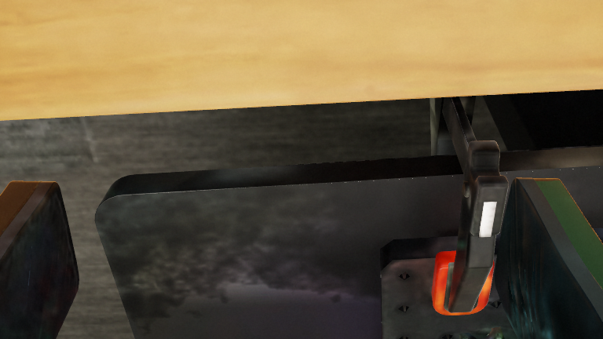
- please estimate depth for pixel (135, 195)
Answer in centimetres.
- Approximately 33.5 centimetres.
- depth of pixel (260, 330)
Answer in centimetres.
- I'd say 39.4 centimetres.
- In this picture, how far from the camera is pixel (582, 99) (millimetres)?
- 514 millimetres or so.
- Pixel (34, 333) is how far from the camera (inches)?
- Approximately 3.6 inches.
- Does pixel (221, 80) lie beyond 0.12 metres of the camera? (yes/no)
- Yes.
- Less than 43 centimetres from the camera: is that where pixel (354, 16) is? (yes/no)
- Yes.
